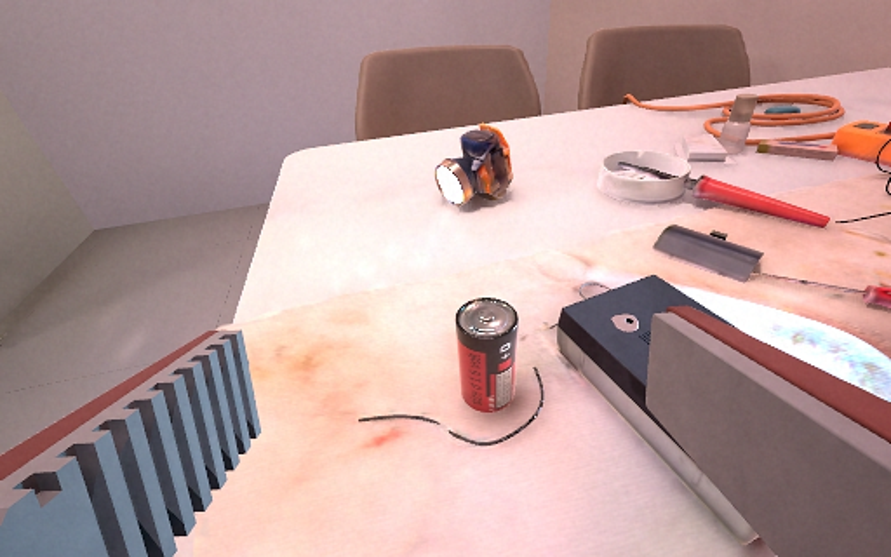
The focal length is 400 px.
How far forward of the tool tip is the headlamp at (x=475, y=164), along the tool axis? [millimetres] 365 mm.
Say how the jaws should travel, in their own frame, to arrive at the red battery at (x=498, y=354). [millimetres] 26 mm to the right, 51 mm down and 116 mm forward.
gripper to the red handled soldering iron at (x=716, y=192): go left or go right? Right.
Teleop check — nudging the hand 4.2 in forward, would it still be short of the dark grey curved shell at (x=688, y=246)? Yep.
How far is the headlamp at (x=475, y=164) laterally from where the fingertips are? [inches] 1.3 in to the right.
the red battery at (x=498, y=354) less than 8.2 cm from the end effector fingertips Nope.
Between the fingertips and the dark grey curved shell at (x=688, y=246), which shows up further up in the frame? The dark grey curved shell at (x=688, y=246).
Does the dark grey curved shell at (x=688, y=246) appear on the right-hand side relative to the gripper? Yep.
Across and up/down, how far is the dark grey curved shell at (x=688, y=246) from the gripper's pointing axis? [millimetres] 195 mm to the right and 22 mm down.
